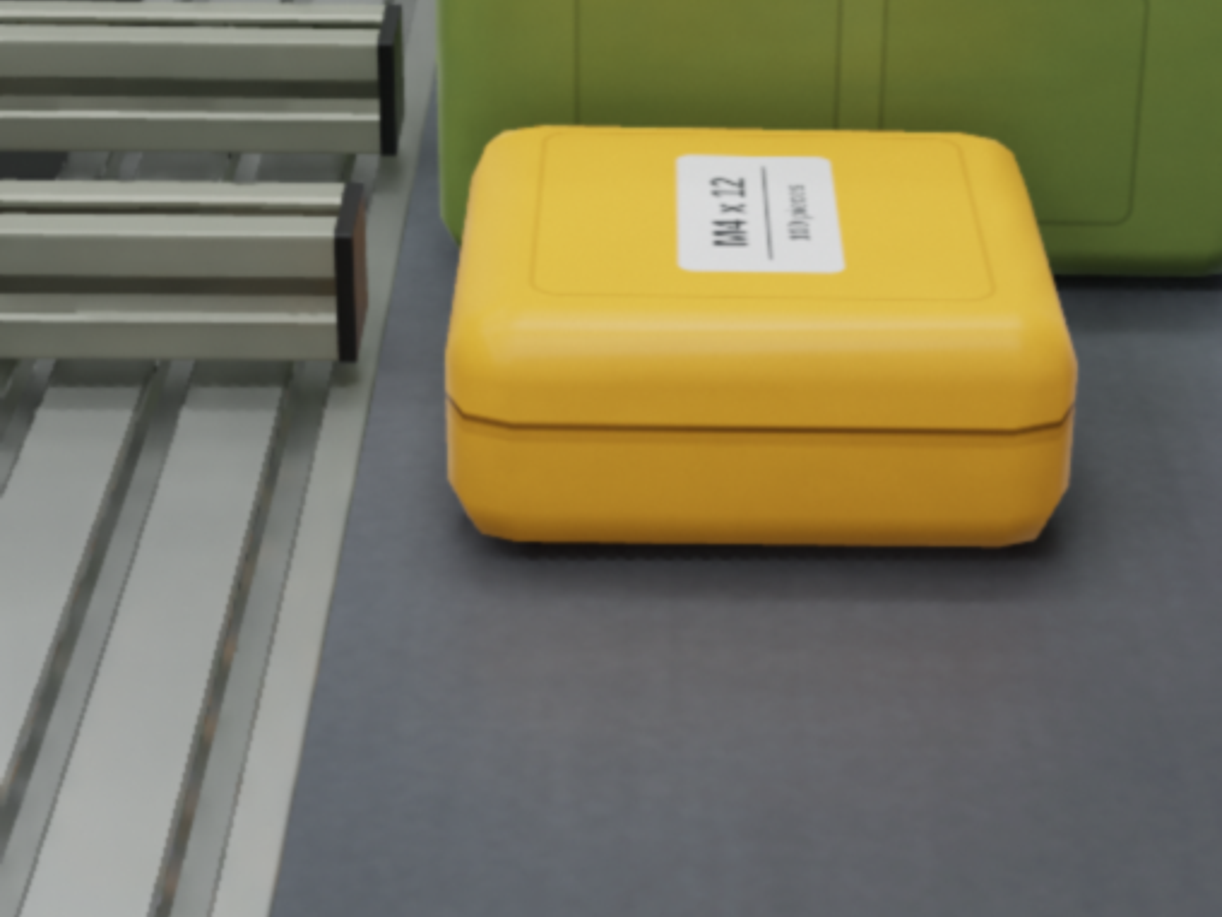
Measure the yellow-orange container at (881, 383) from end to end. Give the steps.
Actual size ~ 11.6 cm
Edge pixels: (450, 332), (1070, 342)
Size in the image = sqrt((1070 - 450)**2 + (342 - 332)**2) = 620 px
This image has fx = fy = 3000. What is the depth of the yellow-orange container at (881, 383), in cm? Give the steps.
Depth = focal length * actual size / size in the image = 3000 * 11.6 / 620 = 56.1 cm
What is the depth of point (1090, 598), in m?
0.569
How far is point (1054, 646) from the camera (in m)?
0.553
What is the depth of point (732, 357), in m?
0.557
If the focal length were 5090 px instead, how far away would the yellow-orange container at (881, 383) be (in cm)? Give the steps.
Depth = focal length * actual size / size in the image = 5090 * 11.6 / 620 = 95.2 cm
